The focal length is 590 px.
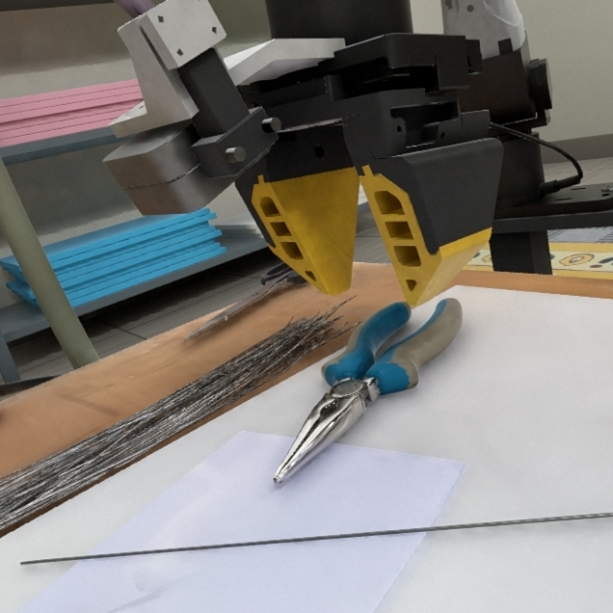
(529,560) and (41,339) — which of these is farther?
(41,339)

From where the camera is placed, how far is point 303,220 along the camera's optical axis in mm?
261

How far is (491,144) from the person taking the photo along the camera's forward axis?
8.77 inches

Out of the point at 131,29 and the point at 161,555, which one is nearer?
the point at 131,29

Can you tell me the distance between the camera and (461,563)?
0.545 feet

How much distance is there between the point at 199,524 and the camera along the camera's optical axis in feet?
0.70

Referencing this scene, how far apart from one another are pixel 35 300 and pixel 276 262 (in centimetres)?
82.2

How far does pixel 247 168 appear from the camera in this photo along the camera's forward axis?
0.639ft

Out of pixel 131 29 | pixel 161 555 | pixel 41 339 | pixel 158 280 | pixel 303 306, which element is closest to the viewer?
pixel 131 29

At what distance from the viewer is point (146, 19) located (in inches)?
5.94

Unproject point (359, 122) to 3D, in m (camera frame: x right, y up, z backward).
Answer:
(0.018, 0.062, -0.196)

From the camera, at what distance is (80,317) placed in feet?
6.41

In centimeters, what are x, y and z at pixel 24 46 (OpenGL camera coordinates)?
(-84.8, 78.3, -178.6)

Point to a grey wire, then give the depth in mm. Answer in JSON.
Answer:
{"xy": [115, 555], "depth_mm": 206}

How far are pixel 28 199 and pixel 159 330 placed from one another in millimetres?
637

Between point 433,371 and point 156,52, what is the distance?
0.19 m

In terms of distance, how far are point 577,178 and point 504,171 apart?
6.2cm

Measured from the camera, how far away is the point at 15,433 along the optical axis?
14.18 inches
